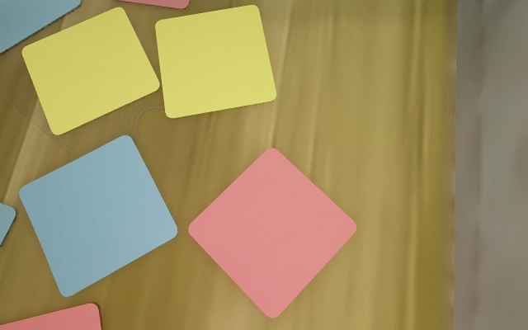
Do you know how wide the pink card near column 264, row 233 is (centimetres)?
7.5cm

How wide does the hand have to open to take the blue card near column 129, row 216 (centimetres)?
7.8cm

Before the grasp: does the yellow card near column 61, row 67 fit within a 10cm grip aperture?
Yes

If you measured straight from the blue card near column 129, row 216 to the pink card near column 264, row 233 with a ruler, what would you get (centimetres)?
8.5cm

